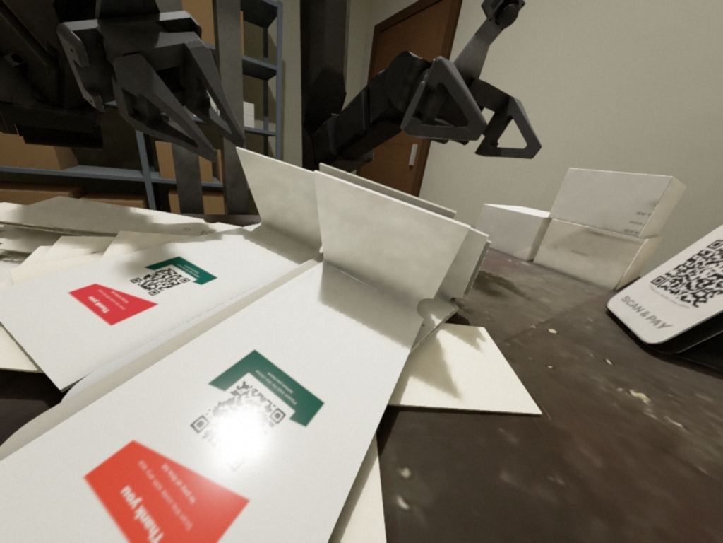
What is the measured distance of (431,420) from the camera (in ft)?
0.465

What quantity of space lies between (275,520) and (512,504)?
10.0 centimetres

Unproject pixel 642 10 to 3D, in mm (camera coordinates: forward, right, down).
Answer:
(1043, 1167, -1080)

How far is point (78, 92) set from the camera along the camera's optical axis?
30.6 cm

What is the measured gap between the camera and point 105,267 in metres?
0.181

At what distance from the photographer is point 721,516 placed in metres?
0.117

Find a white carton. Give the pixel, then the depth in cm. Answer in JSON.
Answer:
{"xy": [585, 199], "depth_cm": 41.4}

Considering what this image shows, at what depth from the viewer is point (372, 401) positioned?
0.123 metres

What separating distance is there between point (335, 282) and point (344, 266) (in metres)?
0.022

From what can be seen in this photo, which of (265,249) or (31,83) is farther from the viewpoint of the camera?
(31,83)

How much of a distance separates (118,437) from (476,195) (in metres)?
1.949

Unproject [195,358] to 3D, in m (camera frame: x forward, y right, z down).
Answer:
(0.121, -0.080, 0.042)

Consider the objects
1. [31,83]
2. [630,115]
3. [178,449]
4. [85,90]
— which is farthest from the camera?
[630,115]

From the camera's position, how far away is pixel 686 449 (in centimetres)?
14.8

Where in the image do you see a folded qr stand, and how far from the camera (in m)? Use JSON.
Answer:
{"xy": [49, 418], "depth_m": 0.092}

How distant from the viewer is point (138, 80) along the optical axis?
0.188 meters

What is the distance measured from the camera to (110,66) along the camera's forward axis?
204 millimetres

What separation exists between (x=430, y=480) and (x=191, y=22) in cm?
38.0

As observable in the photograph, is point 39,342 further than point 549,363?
No
